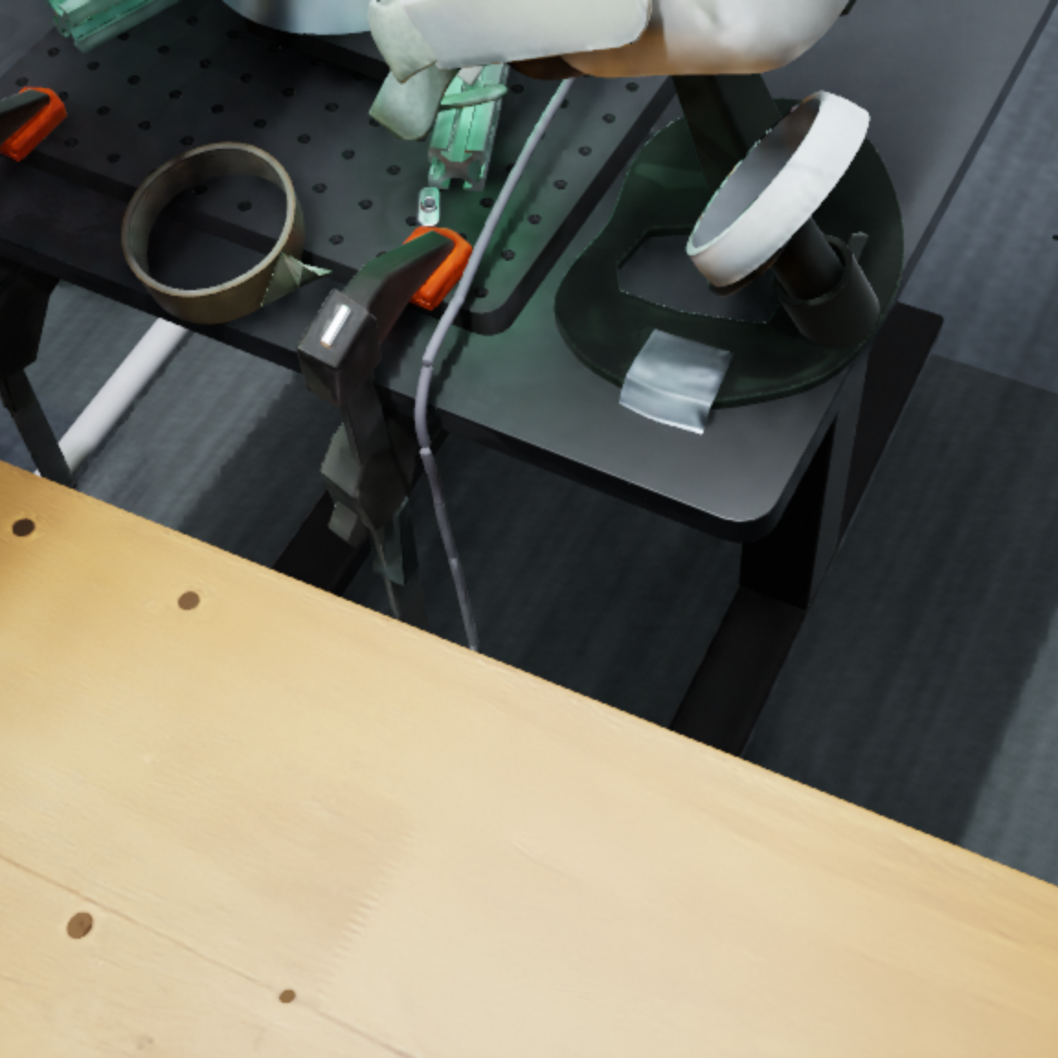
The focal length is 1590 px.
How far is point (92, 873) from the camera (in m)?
0.555
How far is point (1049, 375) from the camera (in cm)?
177.6
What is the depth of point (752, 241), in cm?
59.4
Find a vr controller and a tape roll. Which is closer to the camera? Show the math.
Vr controller: pixel (803, 155), depth: about 58.2 cm
Tape roll: pixel (191, 164), depth: about 73.5 cm
Depths: 58.2 < 73.5
Answer: vr controller
